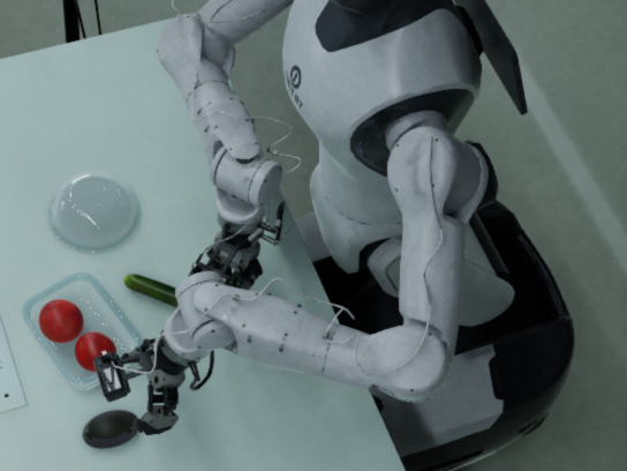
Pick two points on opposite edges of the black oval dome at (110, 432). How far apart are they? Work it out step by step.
Actual span ≈ 6.1 cm
Edges: (110, 411), (110, 447)
Span in pixels = 447 - 411 = 36 px
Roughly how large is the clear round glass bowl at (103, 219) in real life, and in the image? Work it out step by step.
Actual span ≈ 15.4 cm
Edges: (64, 243), (124, 183)
Span in pixels = sqrt((124 - 64)^2 + (243 - 183)^2) = 85 px
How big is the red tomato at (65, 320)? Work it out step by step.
Actual span ≈ 7.7 cm
Edges: (39, 320), (84, 320)
Span in pixels = 84 - 39 = 45 px
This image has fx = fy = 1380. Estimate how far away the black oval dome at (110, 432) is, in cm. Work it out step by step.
Depth = focal length * actual span / span in pixels = 1380 * 6.1 / 36 = 233.8 cm
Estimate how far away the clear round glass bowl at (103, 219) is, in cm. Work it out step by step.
Depth = focal length * actual span / span in pixels = 1380 * 15.4 / 85 = 250.0 cm
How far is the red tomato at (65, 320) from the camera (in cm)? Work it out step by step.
Depth = focal length * actual span / span in pixels = 1380 * 7.7 / 45 = 236.1 cm
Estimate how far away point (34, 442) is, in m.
2.317
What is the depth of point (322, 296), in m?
2.497
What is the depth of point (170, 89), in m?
2.725
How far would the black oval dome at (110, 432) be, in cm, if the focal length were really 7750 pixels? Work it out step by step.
Depth = focal length * actual span / span in pixels = 7750 * 6.1 / 36 = 1313.2 cm
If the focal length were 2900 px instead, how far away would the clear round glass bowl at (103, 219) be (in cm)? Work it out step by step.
Depth = focal length * actual span / span in pixels = 2900 * 15.4 / 85 = 525.4 cm
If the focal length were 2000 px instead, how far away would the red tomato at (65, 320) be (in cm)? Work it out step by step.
Depth = focal length * actual span / span in pixels = 2000 * 7.7 / 45 = 342.2 cm
